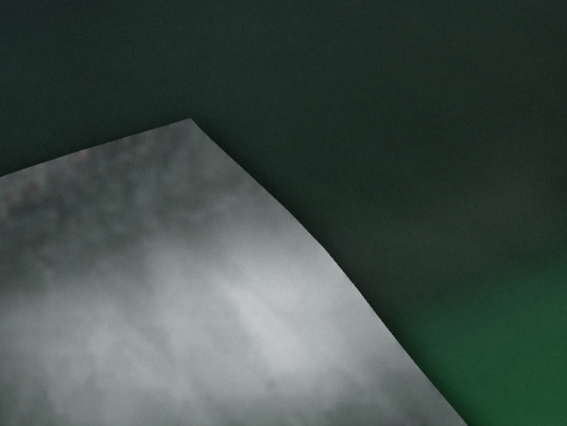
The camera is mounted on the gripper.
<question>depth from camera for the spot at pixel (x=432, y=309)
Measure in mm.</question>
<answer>That's 121 millimeters.</answer>
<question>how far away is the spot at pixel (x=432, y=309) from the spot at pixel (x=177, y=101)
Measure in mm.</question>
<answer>Close to 81 millimeters.</answer>
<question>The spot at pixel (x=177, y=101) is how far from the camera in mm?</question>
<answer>Around 155 millimeters.</answer>
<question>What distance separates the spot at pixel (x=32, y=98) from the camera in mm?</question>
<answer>The spot at pixel (x=32, y=98) sits about 156 millimeters away.</answer>
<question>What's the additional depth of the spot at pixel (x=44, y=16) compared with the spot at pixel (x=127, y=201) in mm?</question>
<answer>The spot at pixel (x=44, y=16) is 49 millimeters farther back.</answer>
